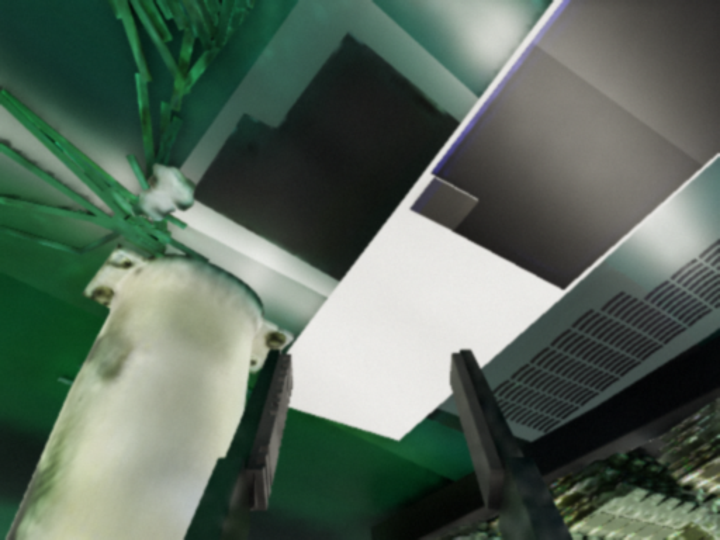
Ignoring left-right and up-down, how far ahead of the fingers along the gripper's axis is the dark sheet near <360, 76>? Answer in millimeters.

62mm

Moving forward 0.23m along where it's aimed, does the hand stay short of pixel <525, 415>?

Nope

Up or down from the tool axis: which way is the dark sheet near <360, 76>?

Up

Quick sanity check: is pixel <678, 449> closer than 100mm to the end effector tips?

Nope

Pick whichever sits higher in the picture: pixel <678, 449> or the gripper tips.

The gripper tips

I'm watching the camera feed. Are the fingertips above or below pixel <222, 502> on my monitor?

Above

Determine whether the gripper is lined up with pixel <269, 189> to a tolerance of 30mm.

Nope

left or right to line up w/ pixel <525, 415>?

Right

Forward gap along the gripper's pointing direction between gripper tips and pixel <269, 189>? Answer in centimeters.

7.6cm

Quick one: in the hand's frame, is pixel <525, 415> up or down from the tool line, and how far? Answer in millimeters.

Down 124mm

